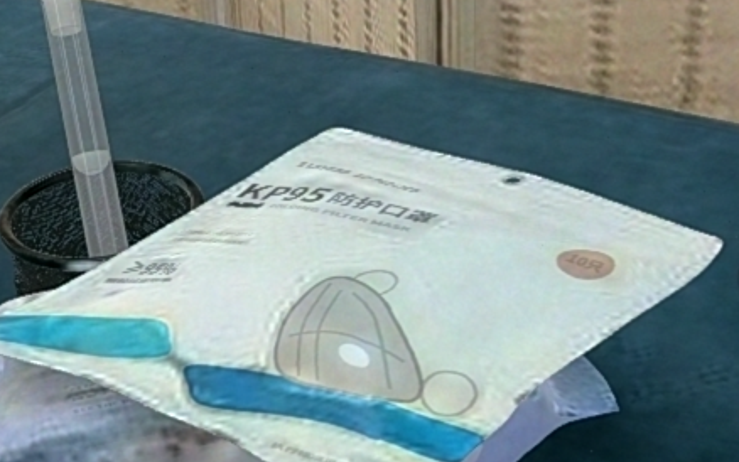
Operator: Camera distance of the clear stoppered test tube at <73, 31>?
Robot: It's roughly 656 millimetres from the lens.
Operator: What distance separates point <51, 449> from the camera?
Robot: Looks like 511 millimetres.
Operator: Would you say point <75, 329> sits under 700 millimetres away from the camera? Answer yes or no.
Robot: Yes.
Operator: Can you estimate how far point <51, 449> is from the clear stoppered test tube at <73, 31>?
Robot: My estimate is 223 millimetres.
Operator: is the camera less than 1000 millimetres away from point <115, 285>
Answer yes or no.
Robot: Yes.
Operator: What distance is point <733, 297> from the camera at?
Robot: Point <733, 297> sits about 709 millimetres away.
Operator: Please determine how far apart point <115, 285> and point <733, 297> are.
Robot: The distance is about 312 millimetres.
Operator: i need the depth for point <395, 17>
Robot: Roughly 1050 millimetres.
